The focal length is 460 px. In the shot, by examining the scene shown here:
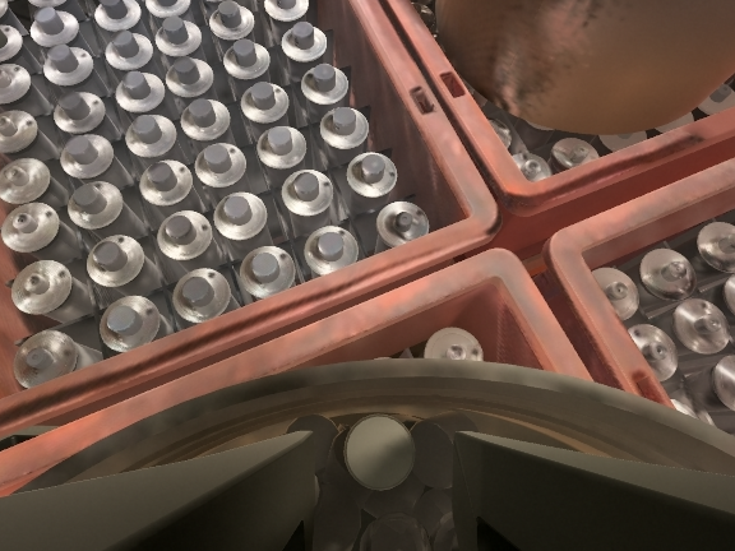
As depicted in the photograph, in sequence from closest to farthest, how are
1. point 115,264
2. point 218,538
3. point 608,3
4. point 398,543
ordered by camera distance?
point 218,538
point 398,543
point 608,3
point 115,264

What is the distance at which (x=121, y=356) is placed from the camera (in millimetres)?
211

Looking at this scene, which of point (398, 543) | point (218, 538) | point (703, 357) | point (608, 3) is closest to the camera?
point (218, 538)

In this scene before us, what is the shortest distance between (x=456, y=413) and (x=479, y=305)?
16.9 cm

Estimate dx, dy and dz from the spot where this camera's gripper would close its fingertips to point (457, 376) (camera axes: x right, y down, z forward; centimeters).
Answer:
(1.2, -1.5, 0.2)

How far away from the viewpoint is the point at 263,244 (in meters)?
0.31

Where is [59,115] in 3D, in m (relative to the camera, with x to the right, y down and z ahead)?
(-0.206, -0.107, 0.301)

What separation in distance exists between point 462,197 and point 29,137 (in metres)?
0.28

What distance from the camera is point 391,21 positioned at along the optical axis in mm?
293

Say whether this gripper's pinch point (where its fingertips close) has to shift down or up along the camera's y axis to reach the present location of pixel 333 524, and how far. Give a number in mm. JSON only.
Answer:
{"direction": "down", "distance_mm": 22}

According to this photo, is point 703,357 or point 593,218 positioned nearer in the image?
point 593,218

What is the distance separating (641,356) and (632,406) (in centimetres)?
17.3

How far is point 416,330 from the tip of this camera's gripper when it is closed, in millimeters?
213

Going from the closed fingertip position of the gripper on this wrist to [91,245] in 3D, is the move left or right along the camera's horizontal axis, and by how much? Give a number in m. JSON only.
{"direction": "left", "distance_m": 0.185}

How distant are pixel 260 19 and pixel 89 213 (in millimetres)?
209

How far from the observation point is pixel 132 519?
2.1 centimetres

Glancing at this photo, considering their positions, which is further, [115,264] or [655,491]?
[115,264]

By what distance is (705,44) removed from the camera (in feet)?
0.77

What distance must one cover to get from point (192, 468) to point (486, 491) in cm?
3.7

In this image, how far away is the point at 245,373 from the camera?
0.695ft

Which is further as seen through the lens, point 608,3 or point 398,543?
point 608,3

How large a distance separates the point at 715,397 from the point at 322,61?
335 millimetres

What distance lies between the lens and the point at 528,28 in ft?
0.83

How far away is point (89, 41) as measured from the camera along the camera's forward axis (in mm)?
364

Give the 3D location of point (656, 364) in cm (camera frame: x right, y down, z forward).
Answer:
(16.2, 5.0, 26.2)

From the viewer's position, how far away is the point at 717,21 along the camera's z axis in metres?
0.22

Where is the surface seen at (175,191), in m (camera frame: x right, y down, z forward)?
(-0.122, -0.053, 0.287)
